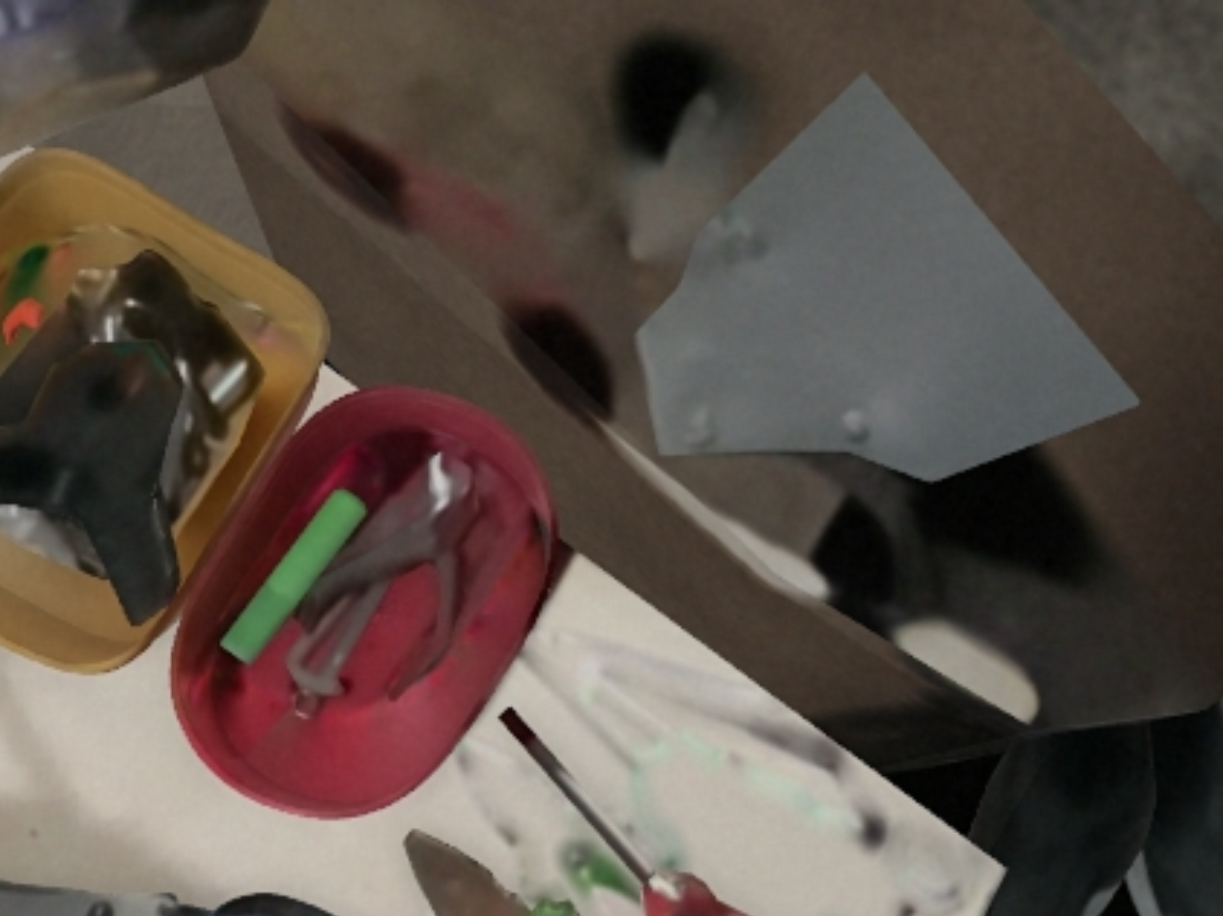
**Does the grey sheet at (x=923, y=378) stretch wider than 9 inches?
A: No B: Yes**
A: No

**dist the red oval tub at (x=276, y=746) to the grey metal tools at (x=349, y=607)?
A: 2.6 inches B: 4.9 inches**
A: 2.6 inches

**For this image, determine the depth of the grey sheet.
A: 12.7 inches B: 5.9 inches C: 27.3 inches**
C: 27.3 inches

